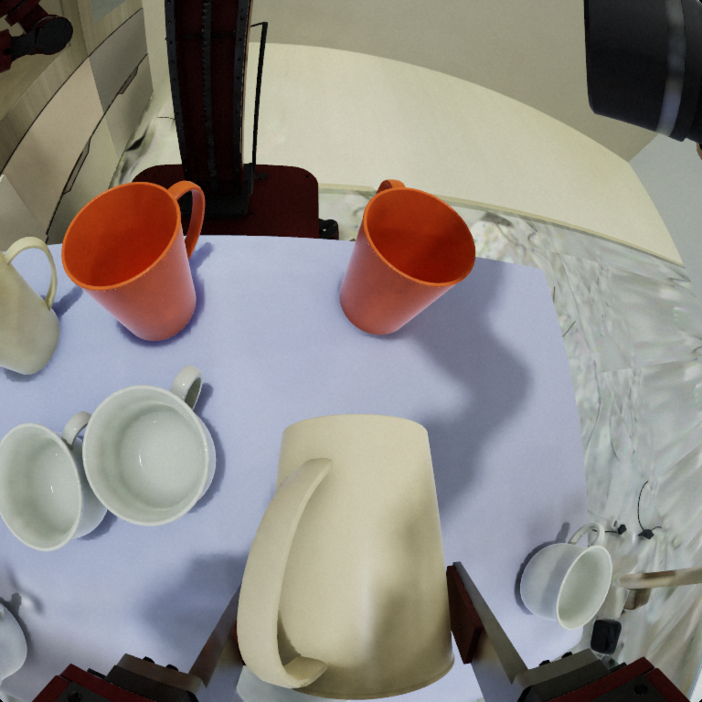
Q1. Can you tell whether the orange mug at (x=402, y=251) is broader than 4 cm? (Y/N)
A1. Y

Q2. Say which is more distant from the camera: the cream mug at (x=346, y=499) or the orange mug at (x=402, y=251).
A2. The more distant is the orange mug.

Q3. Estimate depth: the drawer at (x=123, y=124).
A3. Roughly 100.4 cm from the viewpoint.

